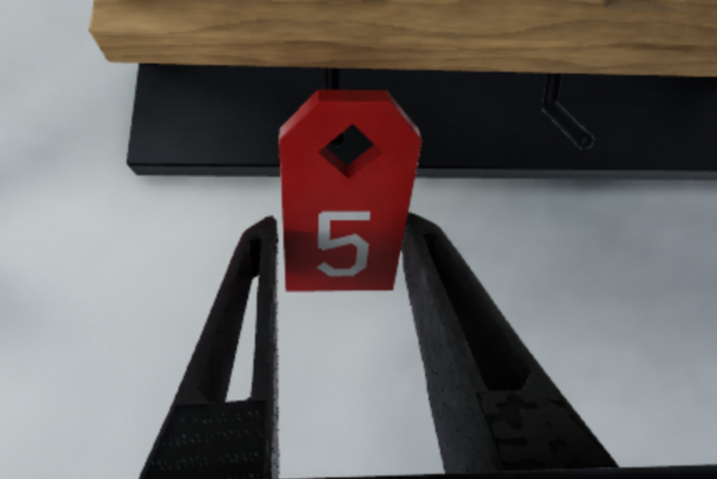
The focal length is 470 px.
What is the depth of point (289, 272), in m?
0.124
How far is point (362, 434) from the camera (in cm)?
18.8
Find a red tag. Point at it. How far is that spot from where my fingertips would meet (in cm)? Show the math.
Where the fingertips would meet: at (342, 232), depth ≈ 12.2 cm
Red tag: at (325, 237), depth ≈ 11.6 cm
Forward = object depth − fingertip depth = 11.6 − 12.2 = -0.6 cm
Right of the fingertips ≈ -0.4 cm
Down from the fingertips ≈ 0.1 cm
Total distance = √(forward² + right² + down²) = √((-0.6)² + (-0.4)² + 0.1²) = 0.7 cm
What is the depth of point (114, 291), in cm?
19.9
